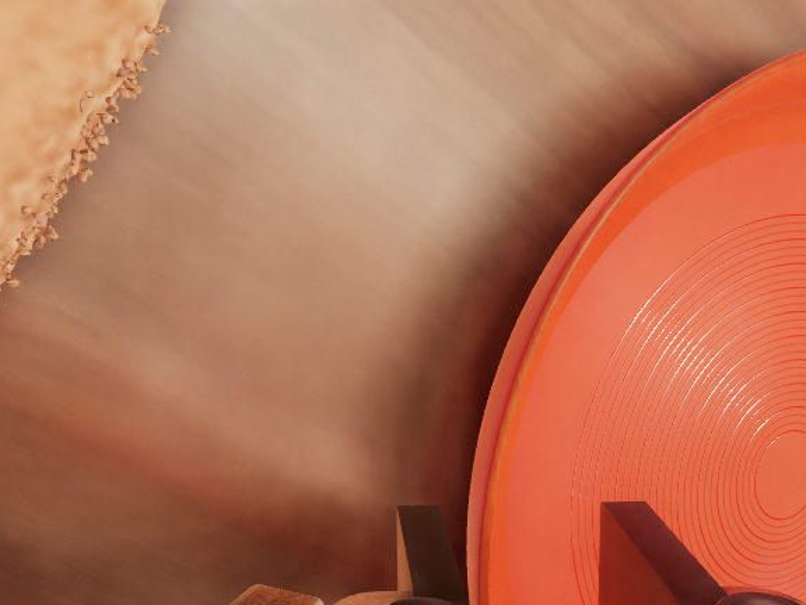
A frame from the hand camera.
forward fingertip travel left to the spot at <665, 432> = 4 centimetres
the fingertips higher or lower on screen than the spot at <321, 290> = lower
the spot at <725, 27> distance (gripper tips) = 12 centimetres
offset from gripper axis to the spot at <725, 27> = right: 5 centimetres / up: 9 centimetres
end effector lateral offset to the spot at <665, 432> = right: 4 centimetres
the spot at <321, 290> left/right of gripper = left
